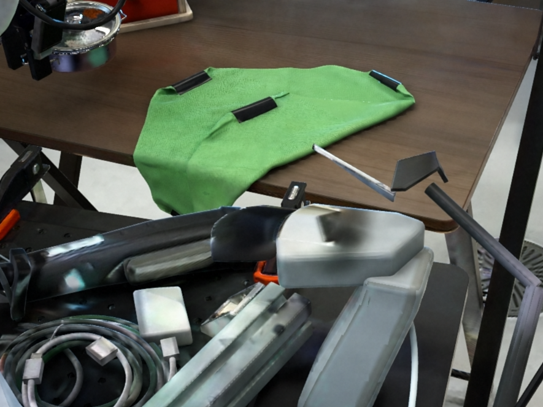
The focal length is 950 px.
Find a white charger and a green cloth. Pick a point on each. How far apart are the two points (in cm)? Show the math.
White charger: at (160, 306), depth ≈ 75.2 cm
Green cloth: at (208, 115), depth ≈ 104.3 cm
Gap in the image plane ≈ 18.8 cm
Depth gap = 104.3 - 75.2 = 29.1 cm
Distance = sqrt(gap in the image plane^2 + depth gap^2) = sqrt(18.8^2 + 29.1^2) = 34.6 cm
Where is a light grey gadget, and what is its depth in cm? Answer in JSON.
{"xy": [373, 331], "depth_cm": 64.5}
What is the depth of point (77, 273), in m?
0.763
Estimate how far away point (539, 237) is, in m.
1.953
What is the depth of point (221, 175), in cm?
95.7
